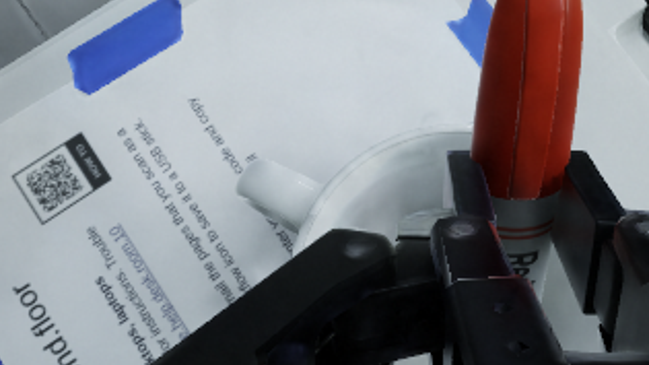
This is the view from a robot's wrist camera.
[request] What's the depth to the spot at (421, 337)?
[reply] approximately 13 cm
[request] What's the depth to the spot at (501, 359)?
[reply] approximately 9 cm
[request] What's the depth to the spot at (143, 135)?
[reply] approximately 35 cm
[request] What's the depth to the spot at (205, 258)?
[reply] approximately 34 cm
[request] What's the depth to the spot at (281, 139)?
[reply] approximately 35 cm
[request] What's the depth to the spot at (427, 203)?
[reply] approximately 33 cm
